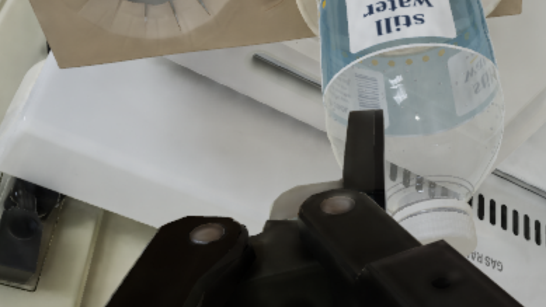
end effector approach offset of the plug at (x=10, y=247) ... 8.0 inches
the plug at (x=10, y=247) L/R of the fingertips ... Left
tool-frame move to pixel (x=89, y=149) ... Left: 7.1 inches; down: 4.4 inches; forward: 9.5 inches
hand lateral shift for pixel (x=218, y=91) ... Left: 4.9 inches
pixel (x=218, y=91) forward offset from fingertips along the approach axis ... 12.1 inches
